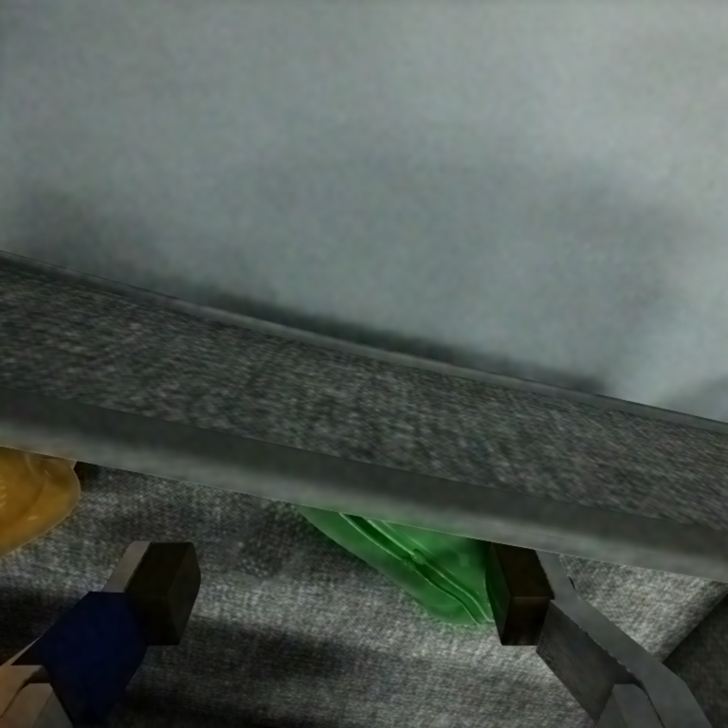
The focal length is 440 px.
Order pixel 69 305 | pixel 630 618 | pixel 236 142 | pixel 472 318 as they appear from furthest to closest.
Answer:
pixel 472 318 > pixel 236 142 > pixel 630 618 > pixel 69 305

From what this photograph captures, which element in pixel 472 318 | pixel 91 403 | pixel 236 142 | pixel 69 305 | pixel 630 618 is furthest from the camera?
pixel 472 318

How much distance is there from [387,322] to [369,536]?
0.12 meters

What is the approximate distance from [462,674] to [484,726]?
3.7cm

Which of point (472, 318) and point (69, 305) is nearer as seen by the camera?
point (69, 305)

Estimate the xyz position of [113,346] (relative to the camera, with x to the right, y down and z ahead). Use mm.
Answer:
(-47, -3, 82)

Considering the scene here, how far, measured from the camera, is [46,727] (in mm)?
75

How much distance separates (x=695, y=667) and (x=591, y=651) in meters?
0.10

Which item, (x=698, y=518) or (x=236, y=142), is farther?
(x=236, y=142)

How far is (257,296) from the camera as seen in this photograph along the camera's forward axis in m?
0.20

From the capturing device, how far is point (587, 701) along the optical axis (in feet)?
0.29

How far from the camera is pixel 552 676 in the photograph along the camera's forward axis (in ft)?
0.54

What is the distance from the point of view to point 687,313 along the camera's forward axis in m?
0.20

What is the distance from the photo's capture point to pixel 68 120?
0.17 meters

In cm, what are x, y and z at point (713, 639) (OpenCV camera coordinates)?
(11.5, 9.1, 14.4)

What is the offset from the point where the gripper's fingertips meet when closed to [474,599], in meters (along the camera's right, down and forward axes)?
(0.035, 0.013, 0.004)

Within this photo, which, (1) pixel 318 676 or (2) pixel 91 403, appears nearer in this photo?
(2) pixel 91 403

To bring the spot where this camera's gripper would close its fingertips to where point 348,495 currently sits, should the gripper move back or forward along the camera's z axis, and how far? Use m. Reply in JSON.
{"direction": "back", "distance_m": 0.054}

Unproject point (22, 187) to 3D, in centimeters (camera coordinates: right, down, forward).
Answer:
(-14.1, -7.3, 18.1)

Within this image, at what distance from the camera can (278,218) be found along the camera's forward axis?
185 millimetres

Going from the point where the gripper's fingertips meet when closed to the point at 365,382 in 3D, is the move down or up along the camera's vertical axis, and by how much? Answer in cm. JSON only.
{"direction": "up", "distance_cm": 4.6}

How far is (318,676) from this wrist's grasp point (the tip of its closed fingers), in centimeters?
8.7

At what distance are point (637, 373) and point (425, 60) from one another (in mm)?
170

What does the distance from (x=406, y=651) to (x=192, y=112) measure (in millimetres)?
218

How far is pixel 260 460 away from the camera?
0.06 metres

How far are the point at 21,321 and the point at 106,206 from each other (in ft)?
0.41

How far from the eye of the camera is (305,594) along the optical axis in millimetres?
146
